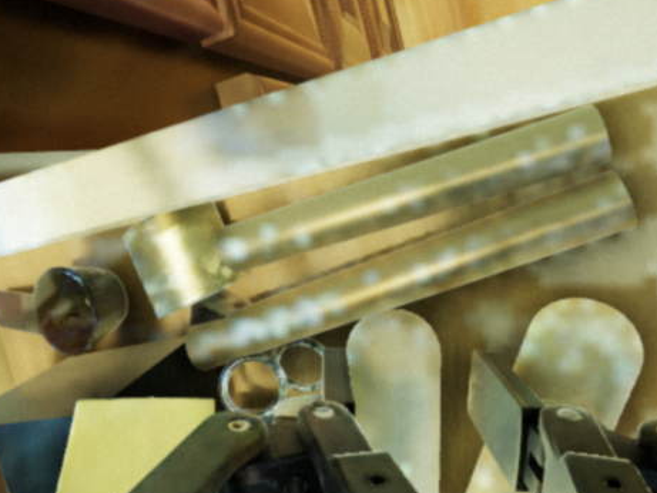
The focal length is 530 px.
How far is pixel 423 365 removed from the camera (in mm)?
165

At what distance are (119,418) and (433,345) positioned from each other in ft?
0.308

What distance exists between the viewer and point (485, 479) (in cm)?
16.8

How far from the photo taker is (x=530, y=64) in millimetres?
90

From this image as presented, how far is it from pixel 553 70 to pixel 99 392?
5.68 inches

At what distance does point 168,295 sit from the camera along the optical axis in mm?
165

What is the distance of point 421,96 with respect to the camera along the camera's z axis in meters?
0.096

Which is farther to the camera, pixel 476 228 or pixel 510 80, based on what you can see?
pixel 476 228

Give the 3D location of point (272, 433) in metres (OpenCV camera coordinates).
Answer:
(-0.012, 0.041, 0.118)

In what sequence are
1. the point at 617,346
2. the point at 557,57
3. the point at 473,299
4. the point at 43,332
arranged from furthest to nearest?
the point at 43,332 > the point at 473,299 > the point at 617,346 > the point at 557,57

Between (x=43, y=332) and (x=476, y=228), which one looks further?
(x=43, y=332)

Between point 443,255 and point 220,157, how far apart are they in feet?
0.239

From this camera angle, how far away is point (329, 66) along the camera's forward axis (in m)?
0.351

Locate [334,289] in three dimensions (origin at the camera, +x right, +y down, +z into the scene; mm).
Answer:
(2, 13, 162)

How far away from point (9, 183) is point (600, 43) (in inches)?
5.07

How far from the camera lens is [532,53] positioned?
9.0cm

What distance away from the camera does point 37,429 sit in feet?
0.479

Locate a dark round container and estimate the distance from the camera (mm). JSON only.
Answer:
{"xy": [70, 328], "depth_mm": 203}
